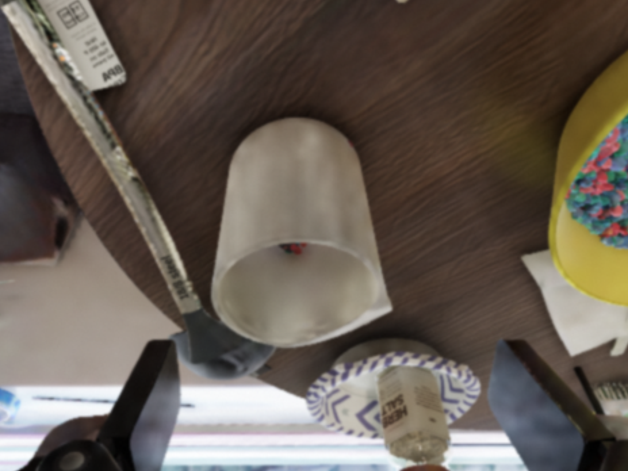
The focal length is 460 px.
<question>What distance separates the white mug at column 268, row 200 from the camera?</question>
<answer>About 8.0 in</answer>
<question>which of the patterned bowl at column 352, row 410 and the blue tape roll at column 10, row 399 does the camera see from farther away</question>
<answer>The blue tape roll</answer>
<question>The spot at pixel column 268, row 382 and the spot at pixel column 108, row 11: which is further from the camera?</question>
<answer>The spot at pixel column 268, row 382</answer>
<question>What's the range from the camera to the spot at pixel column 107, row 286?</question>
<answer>About 38.8 in</answer>
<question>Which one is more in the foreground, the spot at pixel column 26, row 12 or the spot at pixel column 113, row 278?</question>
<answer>The spot at pixel column 26, row 12</answer>
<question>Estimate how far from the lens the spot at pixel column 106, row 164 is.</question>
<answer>About 9.8 in</answer>
